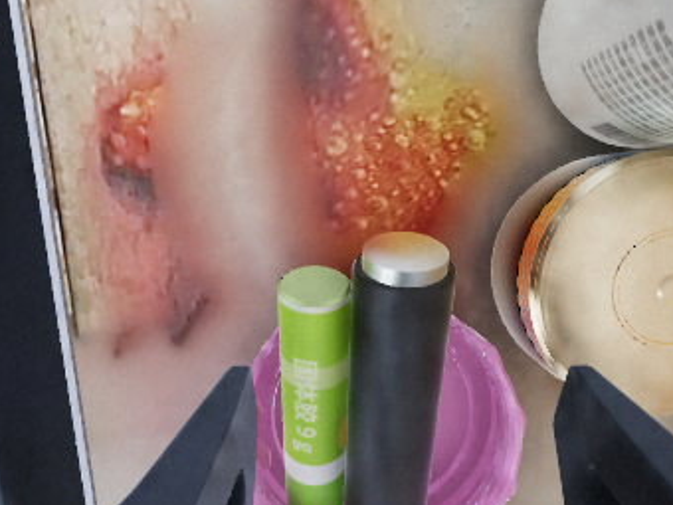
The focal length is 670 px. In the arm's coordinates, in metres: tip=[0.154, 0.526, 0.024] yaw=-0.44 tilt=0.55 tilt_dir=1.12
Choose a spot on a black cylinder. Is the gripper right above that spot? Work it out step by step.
Black cylinder: at (416, 321)
Going straight down, the gripper lands at: (395, 355)
Offset right in the image ≈ 0.003 m
Offset up in the image ≈ 0.007 m
Image right, in the arm's axes = (cos(yaw), sin(yaw)) = (cos(-0.44), sin(-0.44)) = (0.905, -0.426)
Image up, in the arm's axes = (-sin(yaw), cos(yaw)) = (0.426, 0.905)
Move = offset right × image right + offset up × image up = 0.003 × (0.905, -0.426) + 0.007 × (0.426, 0.905) = (0.006, 0.005) m
Goal = tip + move = (0.154, 0.526) + (0.006, 0.005) = (0.160, 0.531) m
Length of the move = √(0.006² + 0.005²) = 0.008 m
Lined up (within 0.02 m)? 0.008 < 0.02, so yes
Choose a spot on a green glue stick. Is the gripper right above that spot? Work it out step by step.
Green glue stick: at (305, 333)
Going straight down, the gripper lands at: (395, 355)
Offset right in the image ≈ -0.018 m
Offset up in the image ≈ 0.004 m
Image right, in the arm's axes = (cos(yaw), sin(yaw)) = (cos(-0.44), sin(-0.44)) = (0.905, -0.426)
Image up, in the arm's axes = (-sin(yaw), cos(yaw)) = (0.426, 0.905)
Move = offset right × image right + offset up × image up = -0.018 × (0.905, -0.426) + 0.004 × (0.426, 0.905) = (-0.015, 0.011) m
Goal = tip + move = (0.154, 0.526) + (-0.015, 0.011) = (0.139, 0.537) m
Length of the move = √((-0.015)² + 0.011²) = 0.019 m
Lined up (within 0.02 m)? 0.019 < 0.02, so yes
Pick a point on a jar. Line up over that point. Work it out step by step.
Jar: at (523, 224)
Going straight down, the gripper lands at: (395, 355)
Offset right in the image ≈ 0.028 m
Offset up in the image ≈ 0.024 m
Image right, in the arm's axes = (cos(yaw), sin(yaw)) = (cos(-0.44), sin(-0.44)) = (0.905, -0.426)
Image up, in the arm's axes = (-sin(yaw), cos(yaw)) = (0.426, 0.905)
Move = offset right × image right + offset up × image up = 0.028 × (0.905, -0.426) + 0.024 × (0.426, 0.905) = (0.036, 0.010) m
Goal = tip + move = (0.154, 0.526) + (0.036, 0.010) = (0.190, 0.536) m
Length of the move = √(0.036² + 0.010²) = 0.037 m
Lined up to begin with (within 0.02 m)? 0.037 ≥ 0.02, so no
